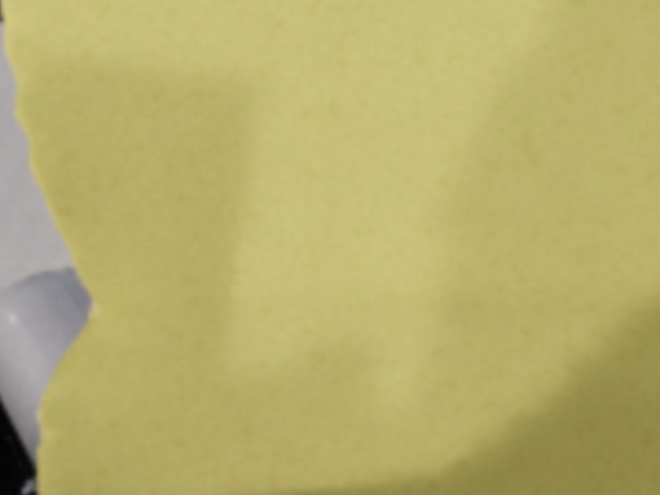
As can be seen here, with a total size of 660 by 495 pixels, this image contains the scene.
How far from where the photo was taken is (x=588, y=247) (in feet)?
0.279

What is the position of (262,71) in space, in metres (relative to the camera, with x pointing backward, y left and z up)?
(-0.085, 0.005, 0.014)

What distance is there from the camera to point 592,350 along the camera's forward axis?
87 millimetres

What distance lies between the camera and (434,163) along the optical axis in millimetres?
85

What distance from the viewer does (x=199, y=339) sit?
90 millimetres

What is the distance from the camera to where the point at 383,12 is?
0.084 metres

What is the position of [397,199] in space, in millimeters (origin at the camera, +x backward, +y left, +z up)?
(-86, -6, 4)

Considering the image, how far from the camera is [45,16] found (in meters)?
0.085

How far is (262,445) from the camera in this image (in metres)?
0.090

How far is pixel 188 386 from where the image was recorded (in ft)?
0.297

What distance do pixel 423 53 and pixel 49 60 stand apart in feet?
0.099

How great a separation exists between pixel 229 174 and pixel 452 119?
19 millimetres

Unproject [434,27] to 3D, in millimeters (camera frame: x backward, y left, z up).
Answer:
(-83, -8, 17)

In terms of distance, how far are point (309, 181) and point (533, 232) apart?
1.9cm

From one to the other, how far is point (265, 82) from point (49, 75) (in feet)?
0.057

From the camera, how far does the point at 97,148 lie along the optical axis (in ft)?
0.286

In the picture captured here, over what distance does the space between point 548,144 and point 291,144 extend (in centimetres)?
2.1

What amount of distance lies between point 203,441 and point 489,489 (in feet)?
0.084
